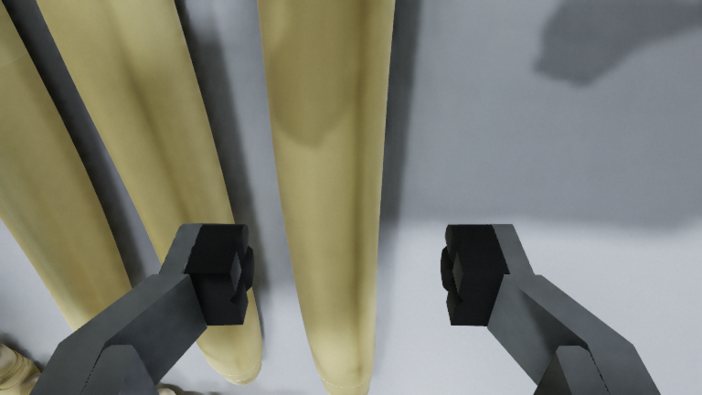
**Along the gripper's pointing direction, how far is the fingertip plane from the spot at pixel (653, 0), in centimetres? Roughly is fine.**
The forward distance from the fingertips along the gripper's pointing direction to the spot at pixel (653, 0) is 3 cm.

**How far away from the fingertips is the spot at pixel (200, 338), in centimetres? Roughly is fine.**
Measured from the fingertips, the spot at pixel (200, 338) is 12 cm away.

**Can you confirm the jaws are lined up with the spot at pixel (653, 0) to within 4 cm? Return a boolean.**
false

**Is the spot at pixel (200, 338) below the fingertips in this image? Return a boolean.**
True.

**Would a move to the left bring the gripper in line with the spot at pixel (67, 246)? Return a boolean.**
true

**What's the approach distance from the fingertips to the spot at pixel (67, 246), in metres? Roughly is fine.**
The remaining forward travel before the fingers are even with the spot at pixel (67, 246) is 0.04 m.

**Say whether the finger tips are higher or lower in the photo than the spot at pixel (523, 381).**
In the photo, the finger tips appear higher than the spot at pixel (523, 381).

